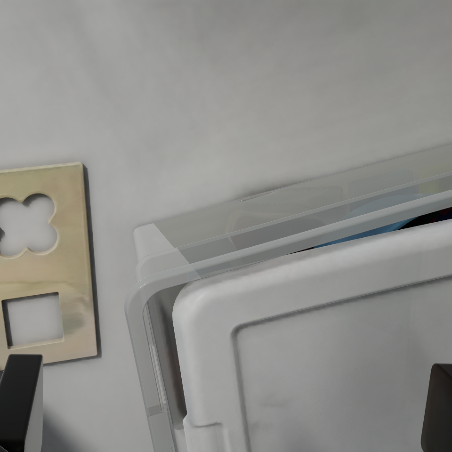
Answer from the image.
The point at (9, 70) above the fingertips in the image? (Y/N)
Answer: Y
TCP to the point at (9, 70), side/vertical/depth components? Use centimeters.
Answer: 8 centimeters to the left / 6 centimeters up / 24 centimeters forward
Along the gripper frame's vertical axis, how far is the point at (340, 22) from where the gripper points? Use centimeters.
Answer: 9 centimeters up
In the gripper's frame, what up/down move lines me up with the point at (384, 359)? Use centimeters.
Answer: 8 centimeters down
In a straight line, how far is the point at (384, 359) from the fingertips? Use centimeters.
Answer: Approximately 22 centimeters
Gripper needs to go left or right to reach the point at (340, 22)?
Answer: Right
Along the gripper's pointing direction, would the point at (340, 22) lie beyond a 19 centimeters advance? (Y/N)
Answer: Y
